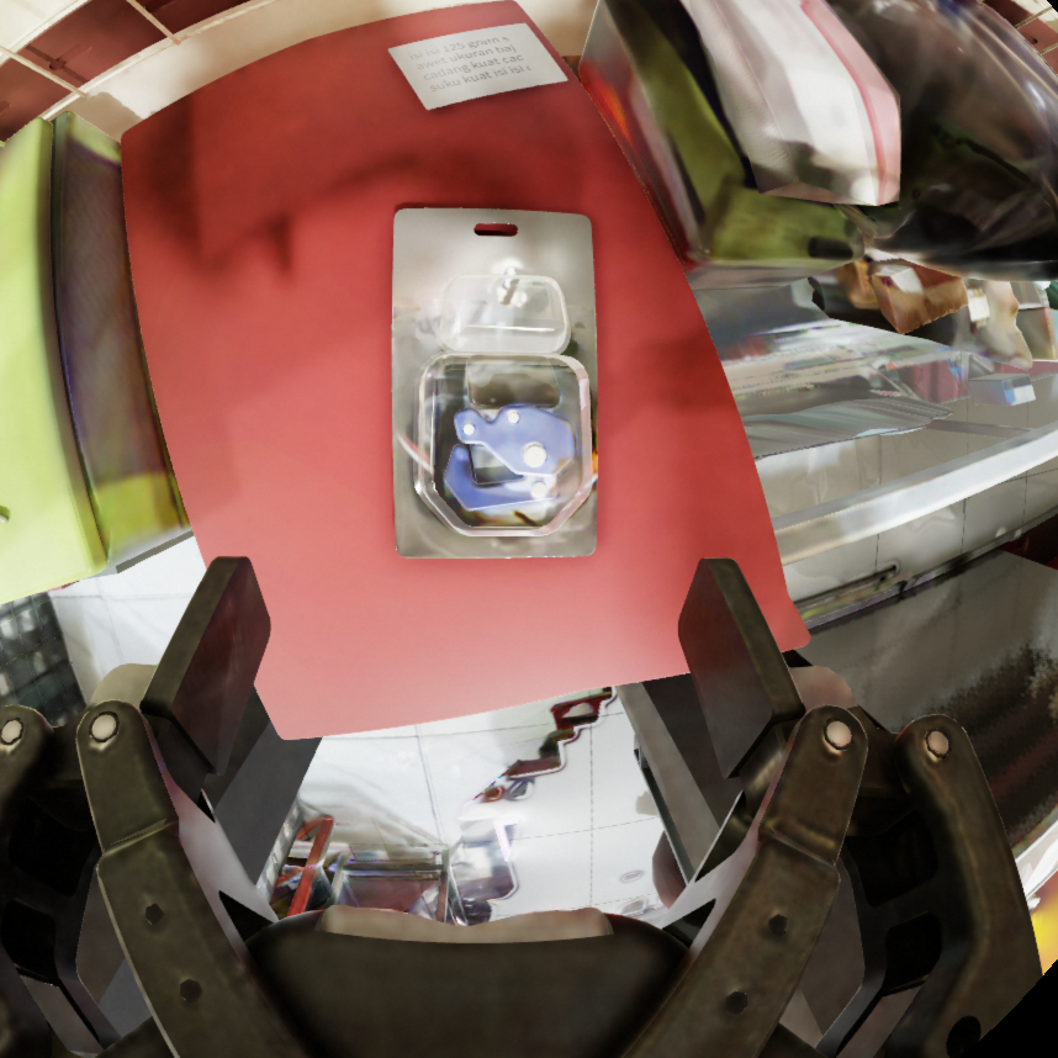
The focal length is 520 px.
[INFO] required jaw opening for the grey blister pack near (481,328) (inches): 3.0
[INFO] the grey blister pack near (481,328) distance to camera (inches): 6.5
